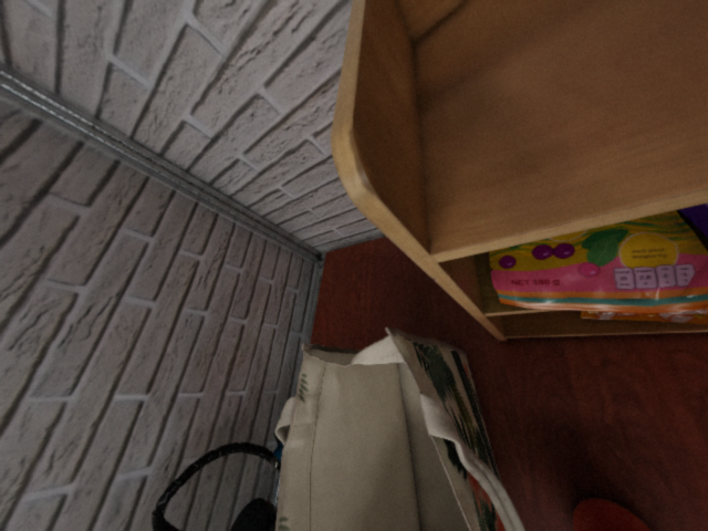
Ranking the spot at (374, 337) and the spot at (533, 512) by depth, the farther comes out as the spot at (374, 337).
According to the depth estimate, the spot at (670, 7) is 10.9 cm from the camera.
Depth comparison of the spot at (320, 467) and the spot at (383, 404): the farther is the spot at (383, 404).
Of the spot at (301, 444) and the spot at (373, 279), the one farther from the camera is the spot at (373, 279).
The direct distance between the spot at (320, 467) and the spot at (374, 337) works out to 27.0 cm.
